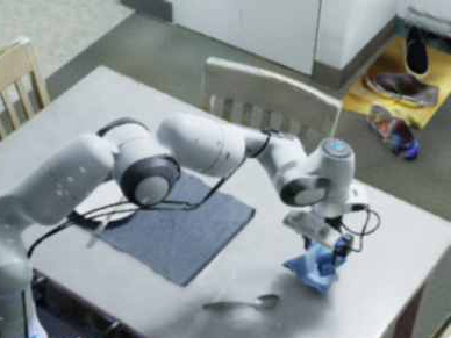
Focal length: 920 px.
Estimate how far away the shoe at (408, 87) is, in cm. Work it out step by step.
Real span ~ 27.8 cm
Edge pixels: (375, 77), (438, 96)
Span in the image = sqrt((438 - 375)**2 + (96 - 77)**2) = 66 px
Distance = focal length * real span / span in the image = 920 * 27.8 / 66 = 387.5 cm
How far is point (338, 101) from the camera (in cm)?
254.7
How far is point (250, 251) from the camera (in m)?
2.335
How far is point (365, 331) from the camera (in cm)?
214.7
